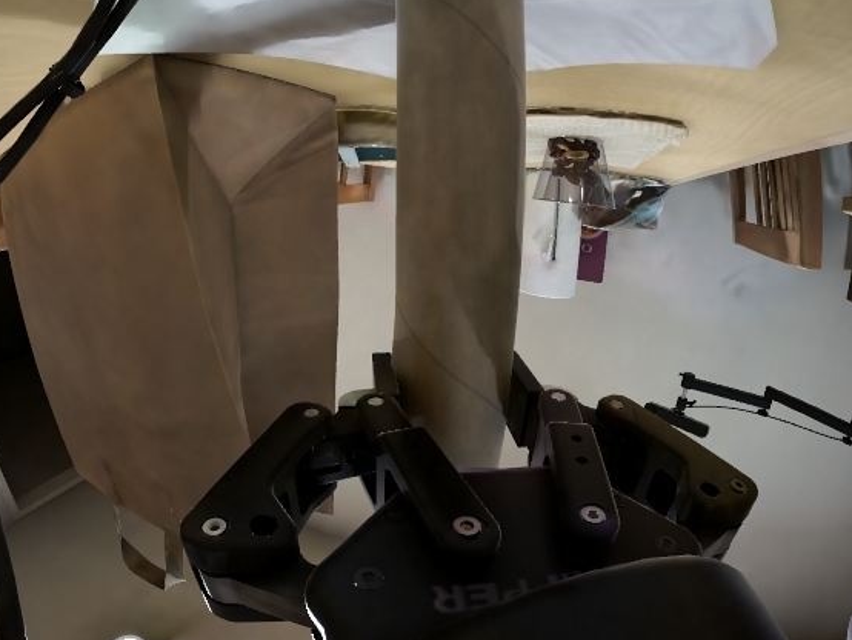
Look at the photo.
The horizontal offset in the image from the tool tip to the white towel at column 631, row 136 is 21 cm right.
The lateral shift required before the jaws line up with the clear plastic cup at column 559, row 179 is 15 cm right.
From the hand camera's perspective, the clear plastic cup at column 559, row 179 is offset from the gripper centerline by 8 cm up.
